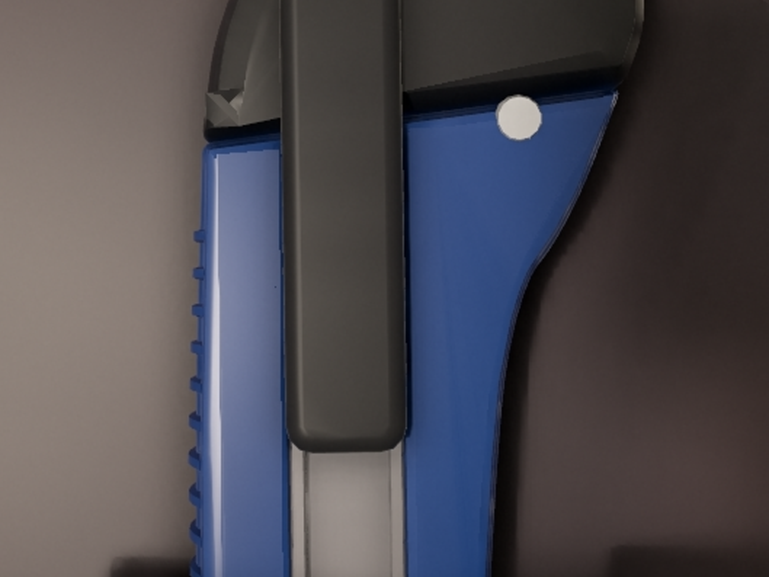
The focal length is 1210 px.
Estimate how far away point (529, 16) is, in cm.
11.3
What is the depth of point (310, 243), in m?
0.110
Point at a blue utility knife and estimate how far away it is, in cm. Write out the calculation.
Location: (381, 39)
Endpoints: (200, 200), (528, 281)
Span in pixels = sqrt((528 - 200)^2 + (281 - 200)^2) = 338 px
Physical span ≈ 3.2 cm
Depth = focal length * physical span / span in pixels = 1210 * 3.2 / 338 = 11.5 cm
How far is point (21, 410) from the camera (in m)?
0.127
